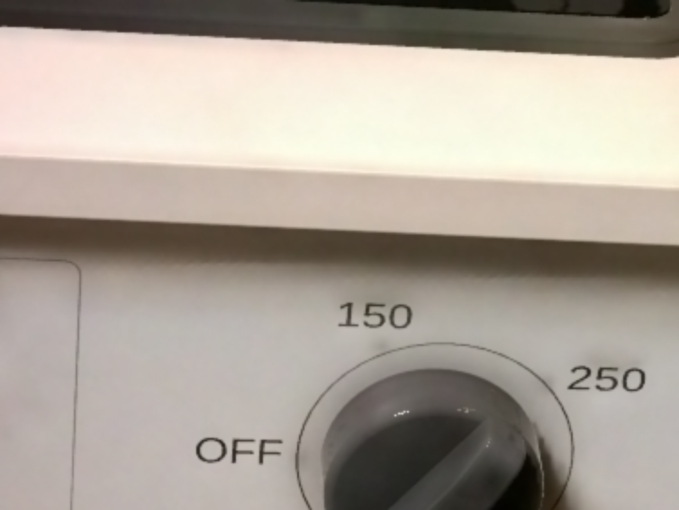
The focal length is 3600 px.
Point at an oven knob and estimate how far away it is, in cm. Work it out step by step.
Pixel: (407, 458)
Edge pixels: (322, 493), (539, 457)
Span in the image = √((539 - 322)² + (493 - 457)²) = 220 px
True span ≈ 3.9 cm
Depth = focal length × true span / span in the image = 3600 × 3.9 / 220 = 63.8 cm
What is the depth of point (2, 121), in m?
0.605
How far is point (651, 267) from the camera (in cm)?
63.5
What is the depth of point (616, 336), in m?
0.644
